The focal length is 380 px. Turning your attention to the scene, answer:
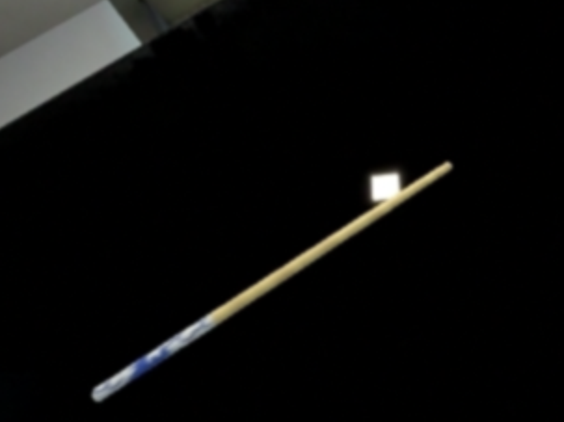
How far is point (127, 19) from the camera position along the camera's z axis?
77.0cm

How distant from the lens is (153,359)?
0.780 feet

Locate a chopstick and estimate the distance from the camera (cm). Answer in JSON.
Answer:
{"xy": [416, 188], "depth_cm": 22.9}

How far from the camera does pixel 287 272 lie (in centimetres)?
23.3

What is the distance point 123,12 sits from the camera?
2.481ft

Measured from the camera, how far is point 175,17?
31.80 inches

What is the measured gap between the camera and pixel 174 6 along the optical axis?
78.8cm

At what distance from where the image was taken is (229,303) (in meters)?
0.236
